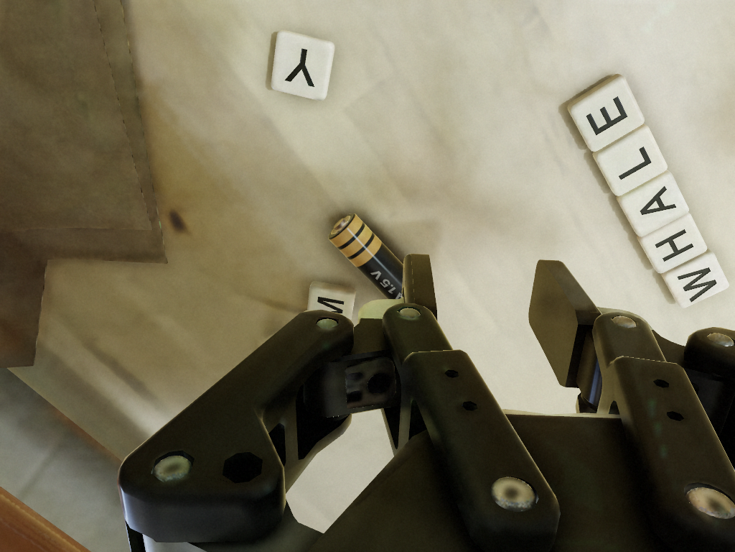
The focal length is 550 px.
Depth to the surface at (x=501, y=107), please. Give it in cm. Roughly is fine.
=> roughly 19 cm
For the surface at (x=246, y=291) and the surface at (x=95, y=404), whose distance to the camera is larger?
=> the surface at (x=95, y=404)
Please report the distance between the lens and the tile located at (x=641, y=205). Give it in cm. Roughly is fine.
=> roughly 20 cm
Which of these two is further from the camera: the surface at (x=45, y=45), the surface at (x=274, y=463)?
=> the surface at (x=45, y=45)
